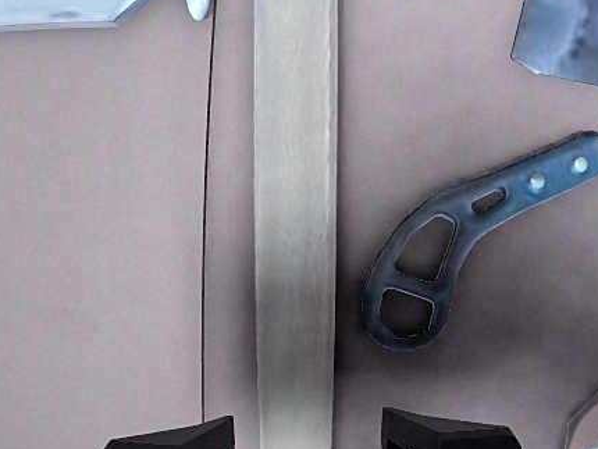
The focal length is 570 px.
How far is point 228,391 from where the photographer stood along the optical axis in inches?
8.95

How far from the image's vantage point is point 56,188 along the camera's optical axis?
8.36 inches

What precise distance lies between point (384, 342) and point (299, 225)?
0.185 ft

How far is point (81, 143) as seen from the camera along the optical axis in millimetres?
210

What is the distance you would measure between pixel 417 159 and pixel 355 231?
0.120 feet

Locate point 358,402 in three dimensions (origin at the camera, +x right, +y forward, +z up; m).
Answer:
(0.024, 0.227, -0.073)

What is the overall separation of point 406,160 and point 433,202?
0.019 meters

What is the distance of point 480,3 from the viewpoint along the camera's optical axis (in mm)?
204

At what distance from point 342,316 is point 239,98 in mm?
93

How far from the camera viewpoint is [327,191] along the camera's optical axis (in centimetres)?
20.4

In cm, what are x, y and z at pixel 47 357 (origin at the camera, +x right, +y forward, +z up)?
(-10.7, 22.3, -5.6)

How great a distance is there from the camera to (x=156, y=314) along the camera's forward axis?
219mm

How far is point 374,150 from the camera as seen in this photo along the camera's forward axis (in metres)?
0.213

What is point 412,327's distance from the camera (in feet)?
0.730
